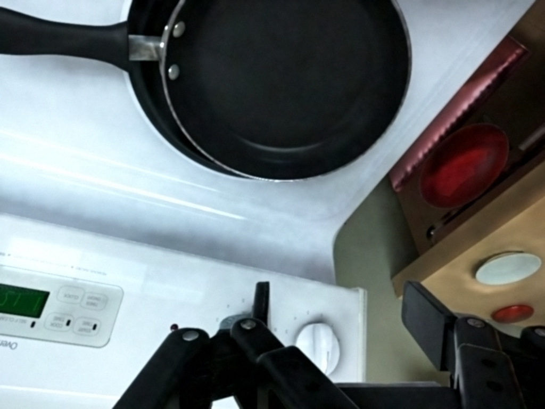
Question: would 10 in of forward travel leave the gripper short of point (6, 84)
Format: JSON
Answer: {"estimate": false}

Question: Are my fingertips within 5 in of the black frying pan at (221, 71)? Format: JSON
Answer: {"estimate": false}

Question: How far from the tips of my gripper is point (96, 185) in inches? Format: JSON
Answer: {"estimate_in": 13.7}

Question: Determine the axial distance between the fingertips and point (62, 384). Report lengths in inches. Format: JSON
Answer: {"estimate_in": 3.1}

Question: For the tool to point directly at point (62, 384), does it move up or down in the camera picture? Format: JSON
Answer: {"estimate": "down"}

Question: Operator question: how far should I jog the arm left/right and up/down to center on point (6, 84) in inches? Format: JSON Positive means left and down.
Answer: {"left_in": 11.5, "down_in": -5.3}

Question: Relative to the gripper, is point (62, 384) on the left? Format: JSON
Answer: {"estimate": true}

